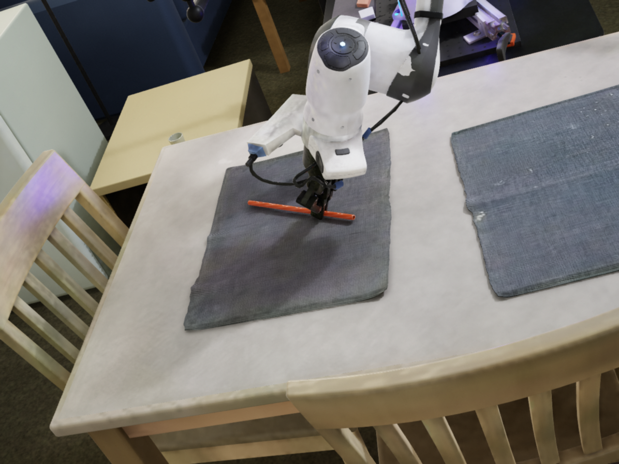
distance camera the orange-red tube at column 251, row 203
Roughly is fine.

142 cm from the camera.

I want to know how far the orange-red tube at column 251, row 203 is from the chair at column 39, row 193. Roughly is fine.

Close to 43 cm.

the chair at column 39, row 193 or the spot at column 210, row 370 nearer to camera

The spot at column 210, row 370 is nearer.

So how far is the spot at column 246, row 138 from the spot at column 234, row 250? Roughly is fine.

They're about 37 cm apart.

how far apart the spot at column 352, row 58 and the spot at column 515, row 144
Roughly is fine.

Looks like 40 cm.

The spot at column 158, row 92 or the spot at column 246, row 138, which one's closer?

The spot at column 246, row 138 is nearer the lens.

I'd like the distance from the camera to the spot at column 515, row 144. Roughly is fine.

Estimated at 132 cm.

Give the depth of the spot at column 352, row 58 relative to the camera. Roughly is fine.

Maybe 105 cm.

